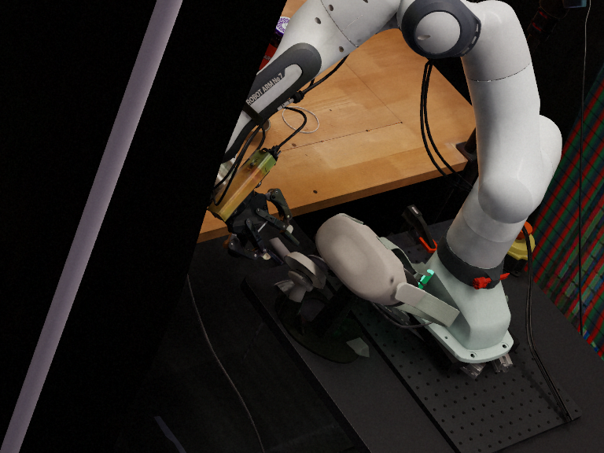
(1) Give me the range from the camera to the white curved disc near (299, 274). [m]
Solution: 2.55m
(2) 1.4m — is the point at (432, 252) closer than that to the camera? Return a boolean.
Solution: false
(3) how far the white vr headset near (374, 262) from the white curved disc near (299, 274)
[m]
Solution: 0.17m
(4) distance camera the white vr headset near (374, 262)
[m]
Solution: 2.44m
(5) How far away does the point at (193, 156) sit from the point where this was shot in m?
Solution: 2.06m
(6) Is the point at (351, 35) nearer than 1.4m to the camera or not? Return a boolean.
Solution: false
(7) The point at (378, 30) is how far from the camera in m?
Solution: 2.34m
